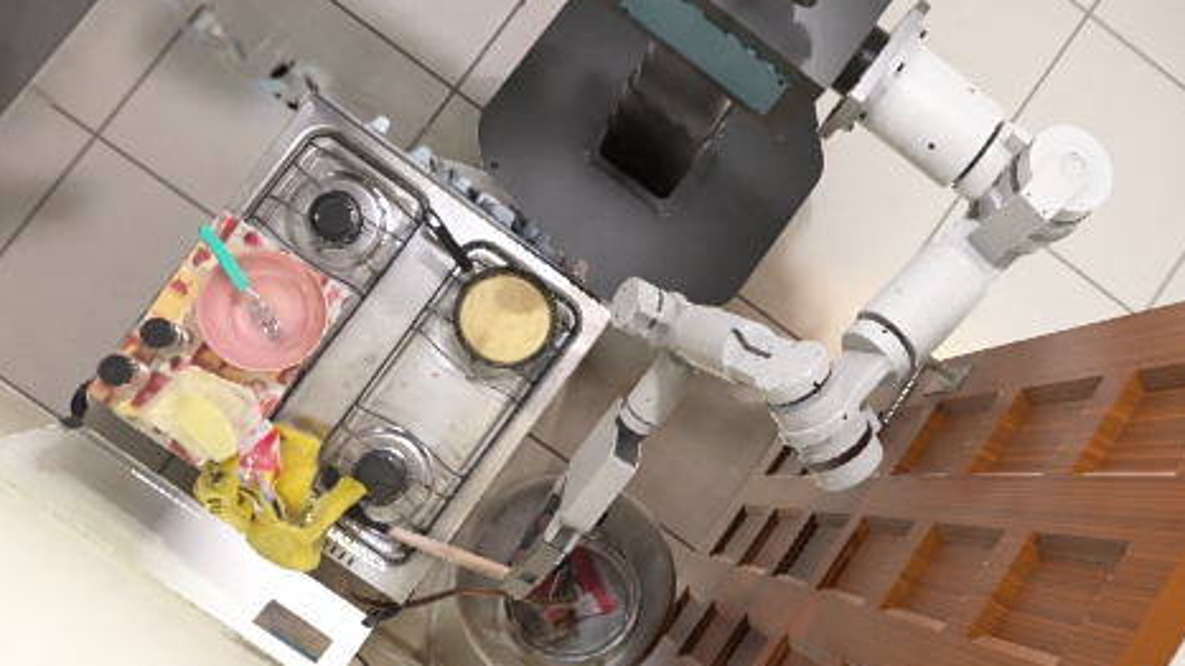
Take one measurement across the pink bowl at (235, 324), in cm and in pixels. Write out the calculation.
Actual size ≈ 16.0 cm
Opposite edges: (196, 310), (328, 310)
Size in pixels = 328 − 196 = 132 px
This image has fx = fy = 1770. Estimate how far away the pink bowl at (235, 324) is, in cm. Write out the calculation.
Distance = focal length × actual size ÷ size in pixels = 1770 × 16.0 ÷ 132 = 214.5 cm
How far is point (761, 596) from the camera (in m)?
2.445
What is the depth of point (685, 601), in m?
3.071
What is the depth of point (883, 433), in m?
2.491
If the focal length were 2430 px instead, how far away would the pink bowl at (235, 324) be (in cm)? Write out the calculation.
Distance = focal length × actual size ÷ size in pixels = 2430 × 16.0 ÷ 132 = 294.5 cm
